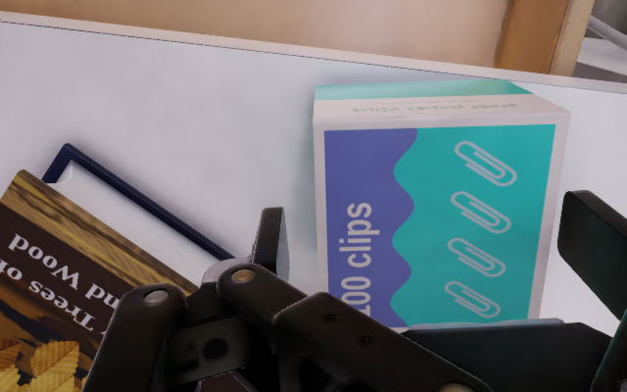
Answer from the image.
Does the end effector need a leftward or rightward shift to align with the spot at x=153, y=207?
Left, judging by the image.
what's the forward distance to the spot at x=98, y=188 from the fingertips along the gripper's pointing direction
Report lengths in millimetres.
That'd be 27 millimetres.
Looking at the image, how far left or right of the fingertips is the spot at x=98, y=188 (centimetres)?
My estimate is 11.8 centimetres left.
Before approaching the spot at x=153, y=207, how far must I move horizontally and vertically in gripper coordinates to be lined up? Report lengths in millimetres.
It's 100 millimetres left and 15 millimetres down in the gripper's frame.
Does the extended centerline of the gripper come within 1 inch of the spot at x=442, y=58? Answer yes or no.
No
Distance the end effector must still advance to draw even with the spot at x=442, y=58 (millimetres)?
195 millimetres ahead.
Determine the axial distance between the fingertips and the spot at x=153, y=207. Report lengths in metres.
0.034 metres ahead.
